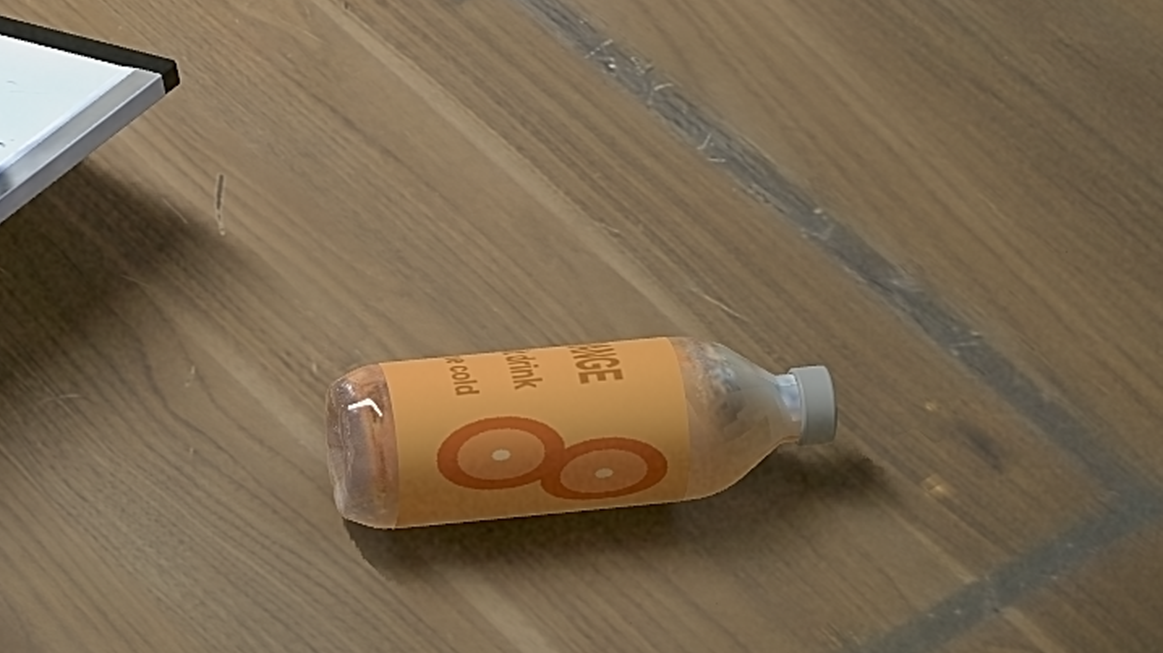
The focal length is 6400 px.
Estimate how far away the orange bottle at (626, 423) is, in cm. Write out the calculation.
True size ≈ 19.8 cm
Edges: (328, 451), (801, 407)
Apparent size = √((801 - 328)² + (451 - 407)²) = 475 px
Distance = focal length × true size / apparent size = 6400 × 19.8 / 475 = 266.8 cm
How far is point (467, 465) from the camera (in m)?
2.63
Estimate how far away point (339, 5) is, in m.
2.91
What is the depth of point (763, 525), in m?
2.68
